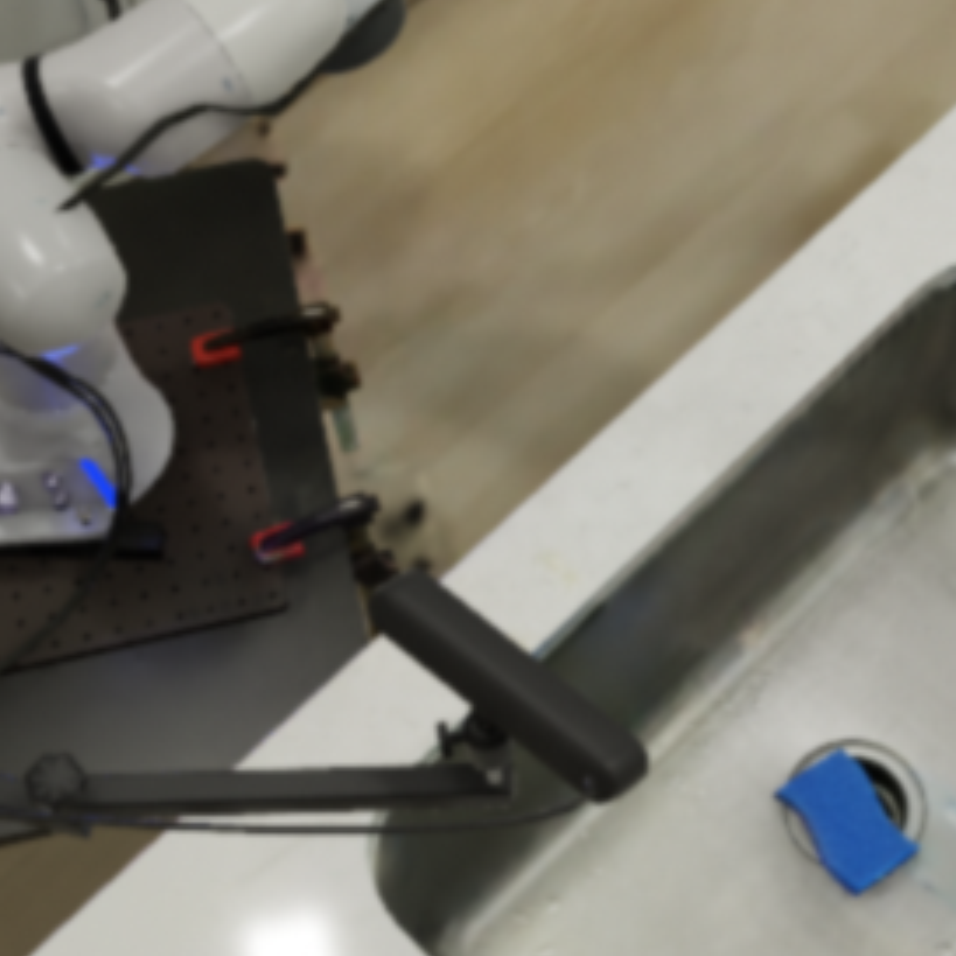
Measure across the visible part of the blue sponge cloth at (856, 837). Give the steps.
True size ≈ 11.2 cm
Edge pixels: (805, 768), (885, 875)
Size in pixels = √((885 − 805)² + (875 − 768)²) = 134 px
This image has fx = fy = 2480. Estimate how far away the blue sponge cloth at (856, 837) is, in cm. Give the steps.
Distance from the camera = focal length × true size / size in pixels = 2480 × 11.2 / 134 = 207.3 cm
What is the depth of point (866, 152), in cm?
323.2
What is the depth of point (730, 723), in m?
2.090
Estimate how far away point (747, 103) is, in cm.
327.2
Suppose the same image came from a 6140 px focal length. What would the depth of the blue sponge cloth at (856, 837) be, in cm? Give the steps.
Distance from the camera = focal length × true size / size in pixels = 6140 × 11.2 / 134 = 513.2 cm
